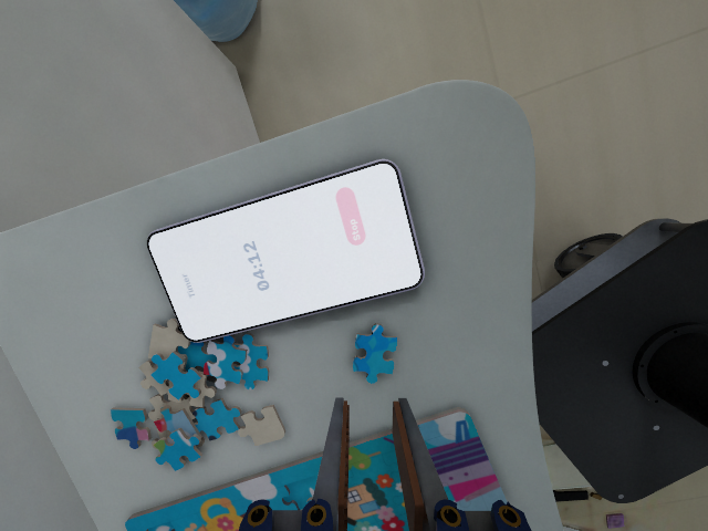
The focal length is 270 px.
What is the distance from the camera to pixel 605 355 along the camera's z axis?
56.4 cm

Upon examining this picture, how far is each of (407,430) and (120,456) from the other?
0.252 meters

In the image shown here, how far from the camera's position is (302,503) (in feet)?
0.695

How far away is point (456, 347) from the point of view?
0.596 feet

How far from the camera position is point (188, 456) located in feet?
0.675

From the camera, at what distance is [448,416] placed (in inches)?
7.31

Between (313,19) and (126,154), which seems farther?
(313,19)

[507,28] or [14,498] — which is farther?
[507,28]

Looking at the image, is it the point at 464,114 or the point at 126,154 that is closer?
the point at 464,114

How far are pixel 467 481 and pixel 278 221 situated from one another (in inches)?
8.89

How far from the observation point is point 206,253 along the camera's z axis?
0.565ft

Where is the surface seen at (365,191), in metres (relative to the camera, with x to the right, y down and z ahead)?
(0.007, -0.043, 0.158)

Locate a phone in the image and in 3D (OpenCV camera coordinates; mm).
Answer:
[318, 246], at (-22, -12, 166)

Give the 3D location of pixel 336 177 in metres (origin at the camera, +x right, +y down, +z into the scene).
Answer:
(-0.010, -0.052, 0.157)

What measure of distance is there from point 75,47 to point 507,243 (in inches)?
21.60

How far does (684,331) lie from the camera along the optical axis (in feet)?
1.743

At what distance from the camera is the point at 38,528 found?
20.5 centimetres

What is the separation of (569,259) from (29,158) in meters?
1.138
